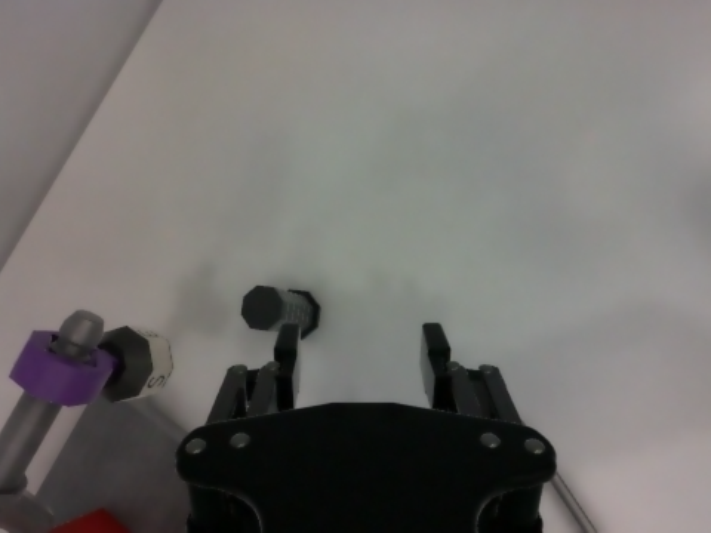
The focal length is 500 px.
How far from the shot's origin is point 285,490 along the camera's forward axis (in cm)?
10.6

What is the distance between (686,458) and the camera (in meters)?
0.248

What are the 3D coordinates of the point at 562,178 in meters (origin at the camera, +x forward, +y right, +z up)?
(0.284, 0.116, 0.050)

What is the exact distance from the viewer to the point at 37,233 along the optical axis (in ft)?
1.217

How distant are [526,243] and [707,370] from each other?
0.107 m

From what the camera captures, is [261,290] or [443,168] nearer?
[261,290]

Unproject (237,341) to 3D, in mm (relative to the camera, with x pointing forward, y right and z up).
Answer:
(317, -75, -47)

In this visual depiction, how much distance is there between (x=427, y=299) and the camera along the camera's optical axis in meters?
0.292

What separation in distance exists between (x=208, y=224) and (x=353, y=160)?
107 mm

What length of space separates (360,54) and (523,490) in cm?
28.7

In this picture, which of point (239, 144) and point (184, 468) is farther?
point (239, 144)

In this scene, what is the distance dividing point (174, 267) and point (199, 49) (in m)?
0.160

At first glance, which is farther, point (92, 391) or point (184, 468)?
point (92, 391)

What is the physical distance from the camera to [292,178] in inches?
12.83

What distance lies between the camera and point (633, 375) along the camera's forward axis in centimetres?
26.0

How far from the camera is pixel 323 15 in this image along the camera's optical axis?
34.0 cm

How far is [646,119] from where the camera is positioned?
0.278 meters
